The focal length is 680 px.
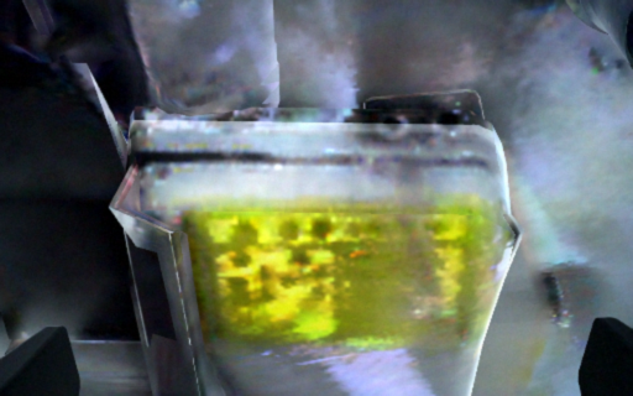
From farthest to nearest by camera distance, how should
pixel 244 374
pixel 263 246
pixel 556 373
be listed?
pixel 556 373
pixel 244 374
pixel 263 246

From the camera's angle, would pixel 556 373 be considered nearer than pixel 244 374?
No

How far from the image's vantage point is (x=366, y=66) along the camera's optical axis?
4.54 inches

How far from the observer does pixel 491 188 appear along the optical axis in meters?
0.116

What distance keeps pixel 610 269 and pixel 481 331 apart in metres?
0.045

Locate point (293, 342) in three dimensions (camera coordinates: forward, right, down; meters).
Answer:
(0.131, -0.004, 0.028)

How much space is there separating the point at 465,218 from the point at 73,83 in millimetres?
66

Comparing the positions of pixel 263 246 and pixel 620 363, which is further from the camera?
pixel 263 246

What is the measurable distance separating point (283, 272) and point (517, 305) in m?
0.072

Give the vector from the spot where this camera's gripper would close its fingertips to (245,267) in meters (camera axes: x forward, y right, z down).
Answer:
(0.009, -0.014, -0.013)

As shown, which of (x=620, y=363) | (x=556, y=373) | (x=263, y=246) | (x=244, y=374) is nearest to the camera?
(x=620, y=363)

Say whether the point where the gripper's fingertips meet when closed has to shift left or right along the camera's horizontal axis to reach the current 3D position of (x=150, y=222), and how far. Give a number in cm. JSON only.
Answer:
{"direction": "left", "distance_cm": 2.8}

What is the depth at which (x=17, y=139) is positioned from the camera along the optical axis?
0.113 meters

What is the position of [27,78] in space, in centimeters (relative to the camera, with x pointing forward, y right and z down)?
(10.1, -4.3, -1.8)

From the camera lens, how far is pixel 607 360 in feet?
0.333

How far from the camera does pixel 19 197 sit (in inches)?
5.04

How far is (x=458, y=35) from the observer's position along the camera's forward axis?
4.37 inches

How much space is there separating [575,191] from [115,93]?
0.297 feet

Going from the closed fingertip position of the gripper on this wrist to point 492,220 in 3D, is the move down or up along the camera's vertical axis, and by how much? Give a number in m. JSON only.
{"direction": "up", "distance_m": 0.021}

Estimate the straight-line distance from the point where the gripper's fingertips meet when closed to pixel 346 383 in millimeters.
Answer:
35

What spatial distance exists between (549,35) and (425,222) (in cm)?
3.6

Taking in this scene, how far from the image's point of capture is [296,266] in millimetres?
120

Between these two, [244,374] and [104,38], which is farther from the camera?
[244,374]

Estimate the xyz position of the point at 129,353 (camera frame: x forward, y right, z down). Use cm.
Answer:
(14.3, -3.9, 3.3)

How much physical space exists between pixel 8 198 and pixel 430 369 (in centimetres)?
8.8

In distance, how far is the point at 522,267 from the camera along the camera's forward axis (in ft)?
0.513

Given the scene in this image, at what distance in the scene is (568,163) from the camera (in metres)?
0.130
